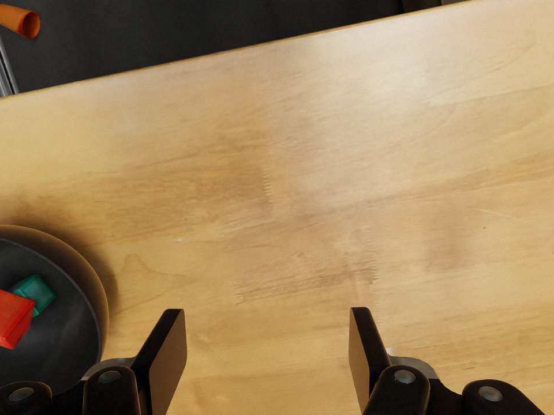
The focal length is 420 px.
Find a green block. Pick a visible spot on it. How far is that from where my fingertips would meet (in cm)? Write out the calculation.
Where the fingertips would meet: pixel (267, 324), depth: about 15.4 cm
Green block: pixel (35, 291), depth: about 37.5 cm
Ahead = object depth - fingertip depth = 37.5 - 15.4 = 22.1 cm
Right of the fingertips: about -21.7 cm
Down from the fingertips: about 3.2 cm
Distance = sqrt(ahead^2 + right^2 + down^2) = sqrt(22.1^2 + (-21.7)^2 + 3.2^2) = 31.1 cm
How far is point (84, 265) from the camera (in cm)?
34.8
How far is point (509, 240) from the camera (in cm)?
37.7
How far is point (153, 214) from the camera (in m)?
0.373
